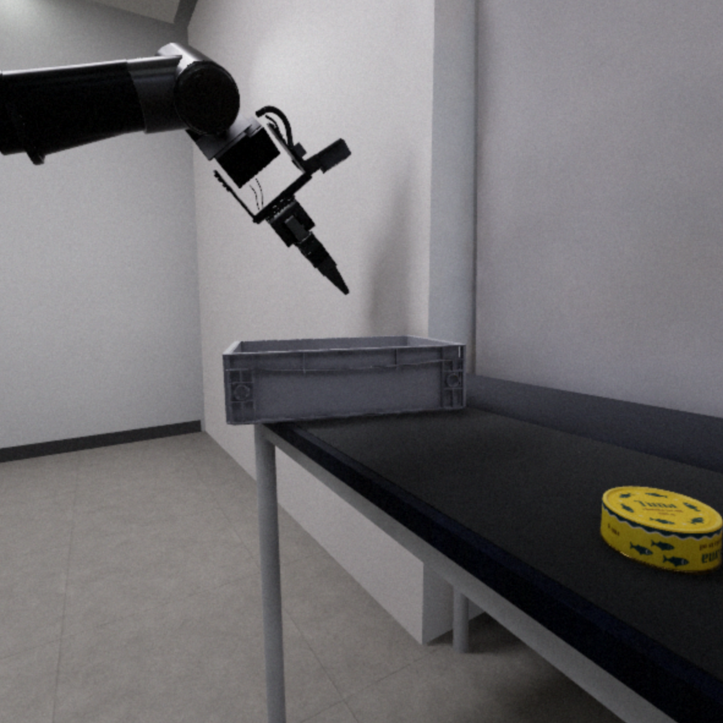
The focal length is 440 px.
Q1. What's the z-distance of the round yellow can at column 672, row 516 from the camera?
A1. 31.3 cm.

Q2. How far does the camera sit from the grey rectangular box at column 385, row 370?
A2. 71.3 cm.

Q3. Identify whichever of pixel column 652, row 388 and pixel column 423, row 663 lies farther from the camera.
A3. Pixel column 423, row 663.

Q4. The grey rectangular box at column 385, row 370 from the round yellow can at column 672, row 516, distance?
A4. 44.8 cm.

